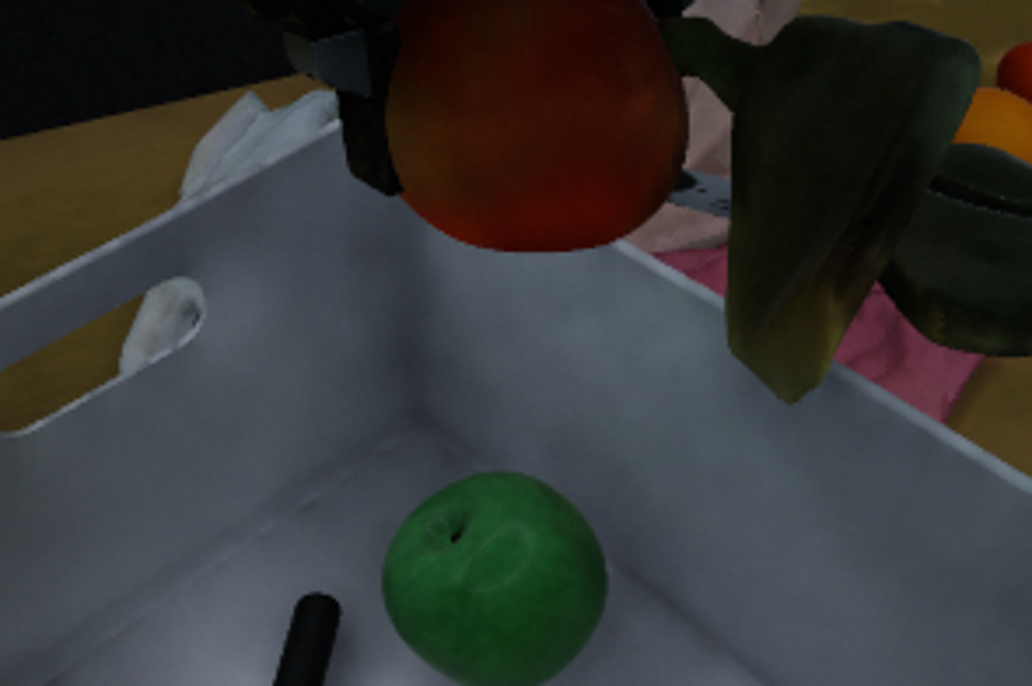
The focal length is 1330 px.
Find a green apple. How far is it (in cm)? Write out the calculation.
Location: (543, 579)
Edge pixels: (419, 658), (573, 504)
Span in pixels = sqrt((573 - 419)^2 + (658 - 504)^2) = 218 px
True span: about 7.5 cm
Depth = focal length * true span / span in pixels = 1330 * 7.5 / 218 = 45.8 cm
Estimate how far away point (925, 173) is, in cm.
21.5
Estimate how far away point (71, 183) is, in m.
0.742
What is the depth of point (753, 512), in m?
0.447
